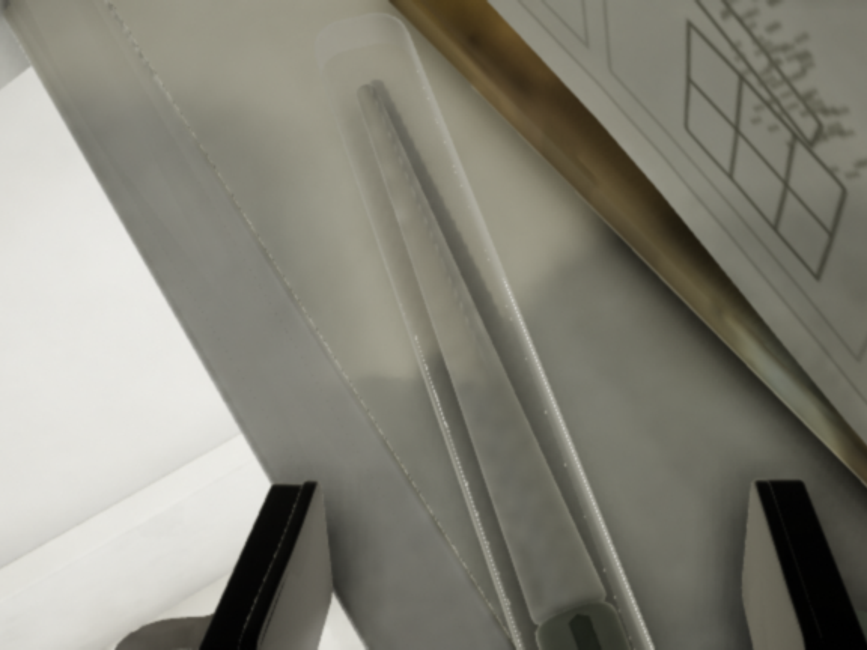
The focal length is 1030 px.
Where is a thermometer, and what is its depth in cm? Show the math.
Location: (511, 510)
Edges: (419, 365), (525, 323)
Apparent size = √((525 − 419)² + (365 − 323)²) = 114 px
Physical size ≈ 1.8 cm
Distance = focal length × physical size ÷ apparent size = 1030 × 1.8 ÷ 114 = 16.3 cm
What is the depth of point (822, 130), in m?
0.114
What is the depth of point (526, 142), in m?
0.192
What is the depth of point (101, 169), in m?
0.185
